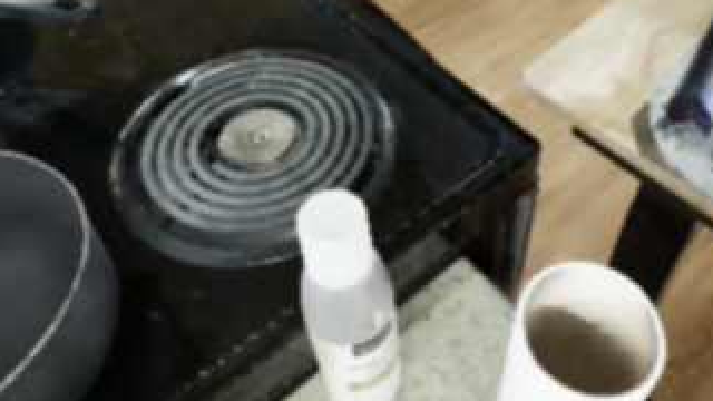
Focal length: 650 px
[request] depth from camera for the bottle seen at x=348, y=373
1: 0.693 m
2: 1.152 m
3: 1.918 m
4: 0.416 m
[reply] 4
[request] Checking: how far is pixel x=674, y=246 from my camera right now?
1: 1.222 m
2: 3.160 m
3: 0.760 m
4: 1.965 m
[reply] 3
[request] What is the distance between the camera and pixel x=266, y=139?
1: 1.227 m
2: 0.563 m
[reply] 2
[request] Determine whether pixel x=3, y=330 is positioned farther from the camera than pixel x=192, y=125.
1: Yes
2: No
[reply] 2
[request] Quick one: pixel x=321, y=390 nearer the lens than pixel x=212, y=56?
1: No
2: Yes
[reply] 2
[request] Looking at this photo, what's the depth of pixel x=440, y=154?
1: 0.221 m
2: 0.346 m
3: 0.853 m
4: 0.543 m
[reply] 4
